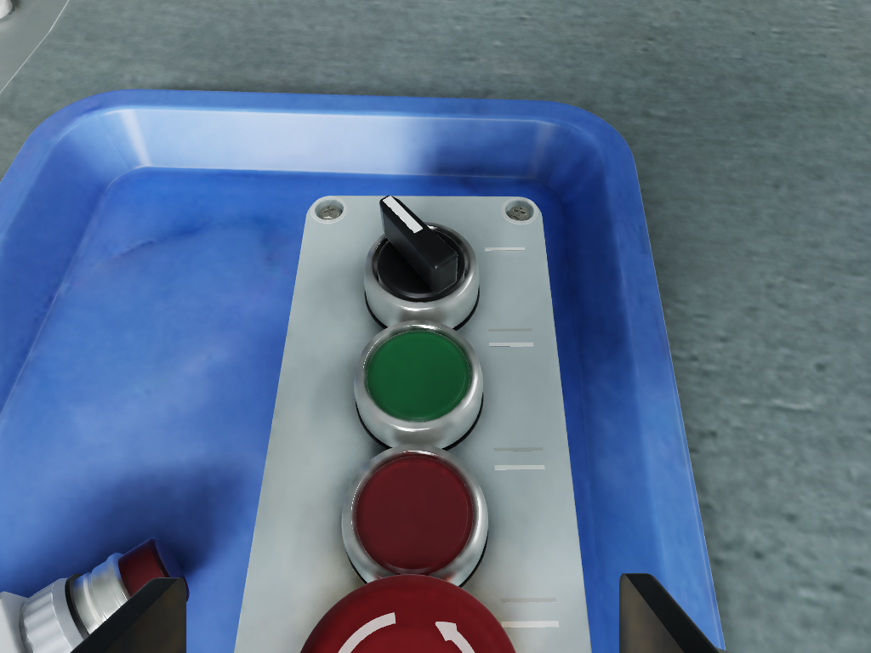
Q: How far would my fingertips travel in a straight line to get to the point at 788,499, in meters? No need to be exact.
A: 0.14 meters.
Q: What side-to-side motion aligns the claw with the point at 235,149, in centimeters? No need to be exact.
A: Left 8 centimeters.
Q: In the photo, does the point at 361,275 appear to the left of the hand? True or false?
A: True.
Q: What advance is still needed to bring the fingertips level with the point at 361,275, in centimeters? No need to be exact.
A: 3 centimeters.
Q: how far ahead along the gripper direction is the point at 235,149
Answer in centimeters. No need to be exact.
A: 14 centimeters.
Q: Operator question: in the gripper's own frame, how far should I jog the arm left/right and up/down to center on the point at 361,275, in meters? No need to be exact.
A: Left 0.01 meters, up 0.07 meters.
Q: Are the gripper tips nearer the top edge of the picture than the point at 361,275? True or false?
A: False.
